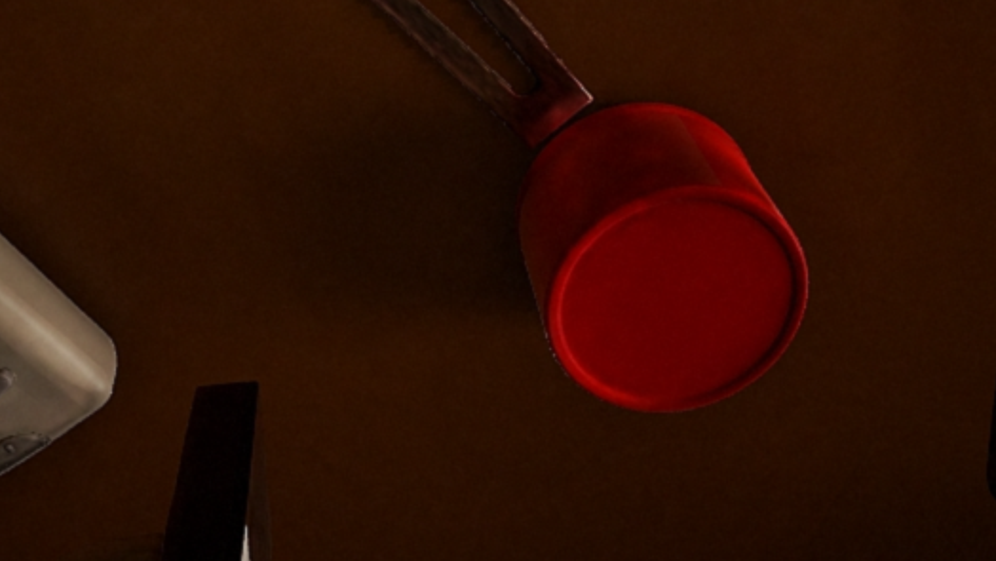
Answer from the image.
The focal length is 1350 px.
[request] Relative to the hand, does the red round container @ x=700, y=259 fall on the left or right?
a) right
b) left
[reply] a
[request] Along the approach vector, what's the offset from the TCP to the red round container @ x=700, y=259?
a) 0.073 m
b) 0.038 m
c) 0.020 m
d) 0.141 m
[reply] a
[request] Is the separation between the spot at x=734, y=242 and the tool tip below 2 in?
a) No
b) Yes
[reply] a
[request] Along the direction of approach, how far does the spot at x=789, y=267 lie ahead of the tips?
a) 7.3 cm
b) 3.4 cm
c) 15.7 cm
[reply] a
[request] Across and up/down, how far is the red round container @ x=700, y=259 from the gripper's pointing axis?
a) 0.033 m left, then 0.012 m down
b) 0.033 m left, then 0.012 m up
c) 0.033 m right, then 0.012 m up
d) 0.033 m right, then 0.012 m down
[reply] d
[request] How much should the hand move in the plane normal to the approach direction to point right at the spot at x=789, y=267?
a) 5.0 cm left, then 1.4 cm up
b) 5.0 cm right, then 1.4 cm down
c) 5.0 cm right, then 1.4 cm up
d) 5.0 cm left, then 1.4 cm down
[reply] b
